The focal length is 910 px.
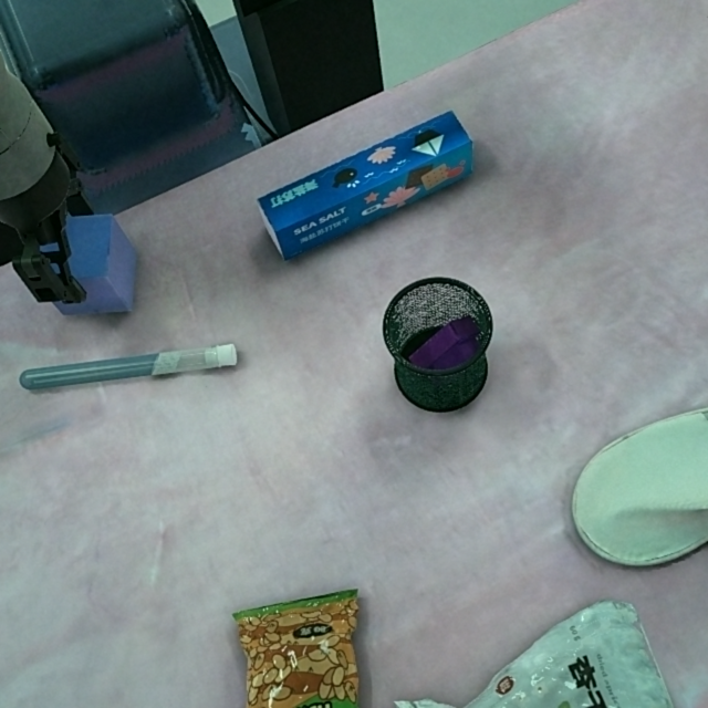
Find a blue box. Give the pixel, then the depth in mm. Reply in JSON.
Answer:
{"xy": [337, 199], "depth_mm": 860}

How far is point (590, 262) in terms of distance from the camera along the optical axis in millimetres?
863

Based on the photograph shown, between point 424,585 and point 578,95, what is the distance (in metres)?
0.524

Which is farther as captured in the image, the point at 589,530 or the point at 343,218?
the point at 343,218

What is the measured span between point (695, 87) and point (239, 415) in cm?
56.7

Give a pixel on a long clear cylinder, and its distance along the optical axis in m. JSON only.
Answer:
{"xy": [94, 371], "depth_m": 0.854}

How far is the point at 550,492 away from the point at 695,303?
0.741ft

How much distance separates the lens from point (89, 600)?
0.786 m

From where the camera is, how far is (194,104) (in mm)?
1123

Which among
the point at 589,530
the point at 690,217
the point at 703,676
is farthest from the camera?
the point at 690,217

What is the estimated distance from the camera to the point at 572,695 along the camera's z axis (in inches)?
26.66

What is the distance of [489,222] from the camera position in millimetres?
893

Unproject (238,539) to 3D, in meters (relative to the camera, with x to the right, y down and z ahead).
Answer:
(-0.101, 0.161, 0.793)

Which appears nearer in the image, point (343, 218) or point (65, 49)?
point (343, 218)

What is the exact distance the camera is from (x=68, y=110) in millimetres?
1045

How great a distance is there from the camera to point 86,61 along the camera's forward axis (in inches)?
39.77

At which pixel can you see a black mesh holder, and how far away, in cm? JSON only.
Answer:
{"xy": [427, 399], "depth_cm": 80.0}

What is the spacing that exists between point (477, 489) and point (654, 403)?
174mm

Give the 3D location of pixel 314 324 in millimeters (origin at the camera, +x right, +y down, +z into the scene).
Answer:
(-37, -28, 869)

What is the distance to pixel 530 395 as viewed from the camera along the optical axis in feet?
2.677
